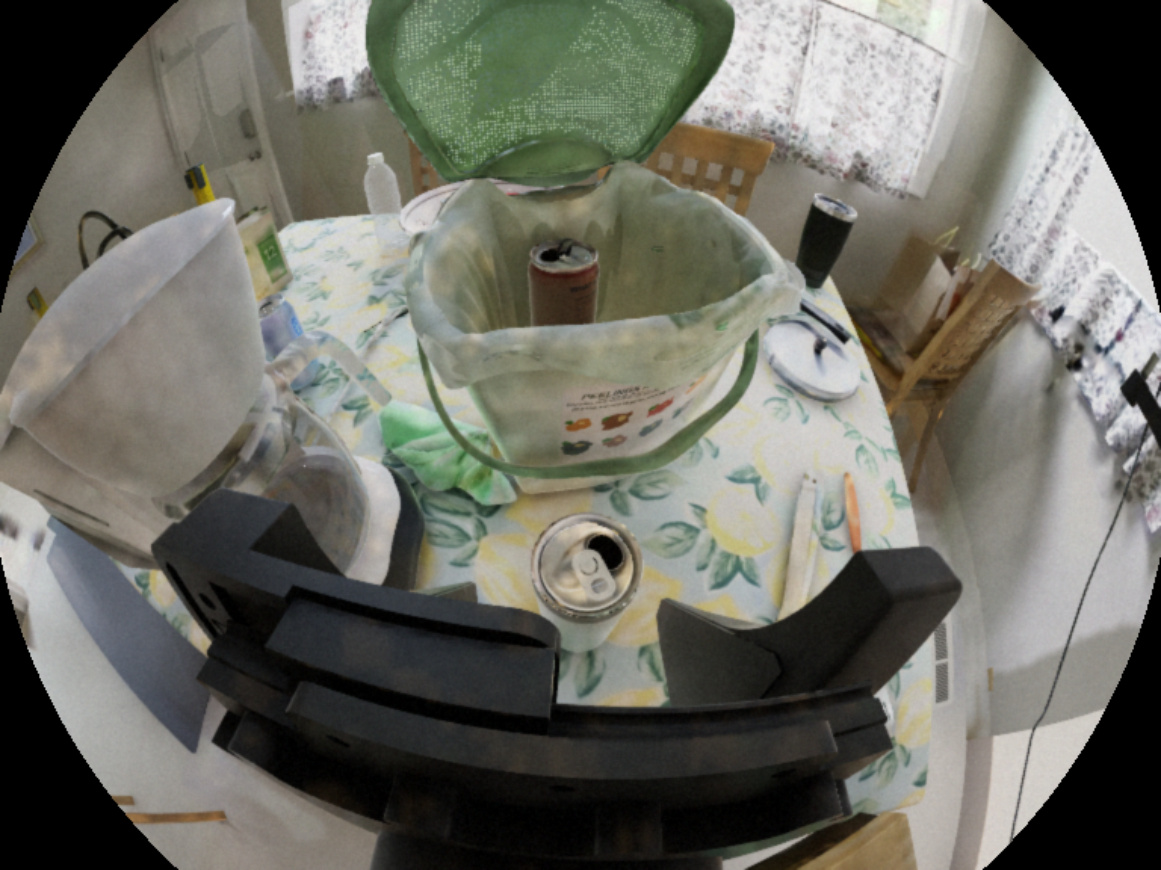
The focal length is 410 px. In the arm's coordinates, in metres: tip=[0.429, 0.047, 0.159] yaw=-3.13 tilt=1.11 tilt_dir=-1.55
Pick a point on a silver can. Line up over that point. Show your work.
Silver can: pixel (573, 589)
Going straight down, the gripper lands at: (566, 643)
Offset right in the picture ≈ 0.002 m
Offset up in the picture ≈ 0.014 m
Picture right, in the arm's axes = (cos(yaw), sin(yaw)) = (cos(-3.13), sin(-3.13)) = (-1.000, -0.012)
Picture up, in the arm's axes = (-sin(yaw), cos(yaw)) = (0.012, -1.000)
Move = offset right × picture right + offset up × picture up = 0.002 × (-1.000, -0.012) + 0.014 × (0.012, -1.000) = (-0.002, -0.014) m
Goal = tip + move = (0.429, 0.047) + (-0.002, -0.014) = (0.427, 0.033) m
Distance to move = √((-0.002)² + (-0.014)²) = 0.014 m
Lined up already (within 0.02 m)? 0.014 < 0.02, so yes
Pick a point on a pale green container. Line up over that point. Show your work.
Pale green container: pixel (454, 289)
Going straight down, the gripper lands at: (566, 643)
Offset right in the picture ≈ -0.091 m
Offset up in the picture ≈ 0.181 m
Picture right, in the arm's axes = (cos(yaw), sin(yaw)) = (cos(-3.13), sin(-3.13)) = (-1.000, -0.012)
Picture up, in the arm's axes = (-sin(yaw), cos(yaw)) = (0.012, -1.000)
Move = offset right × picture right + offset up × picture up = -0.091 × (-1.000, -0.012) + 0.181 × (0.012, -1.000) = (0.093, -0.180) m
Goal = tip + move = (0.429, 0.047) + (0.093, -0.180) = (0.522, -0.133) m
Distance to move = √(0.093² + (-0.180)²) = 0.203 m
Lined up already (within 0.02 m)? 0.203 ≥ 0.02, so no
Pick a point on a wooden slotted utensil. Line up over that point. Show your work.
Wooden slotted utensil: pixel (803, 526)
Going straight down, the gripper lands at: (566, 643)
Offset right in the picture ≈ 0.227 m
Offset up in the picture ≈ 0.120 m
Picture right, in the arm's axes = (cos(yaw), sin(yaw)) = (cos(-3.13), sin(-3.13)) = (-1.000, -0.012)
Picture up, in the arm's axes = (-sin(yaw), cos(yaw)) = (0.012, -1.000)
Move = offset right × picture right + offset up × picture up = 0.227 × (-1.000, -0.012) + 0.120 × (0.012, -1.000) = (-0.226, -0.123) m
Goal = tip + move = (0.429, 0.047) + (-0.226, -0.123) = (0.203, -0.076) m
Distance to move = √((-0.226)² + (-0.123)²) = 0.257 m
Lined up already (within 0.02 m)? 0.257 ≥ 0.02, so no
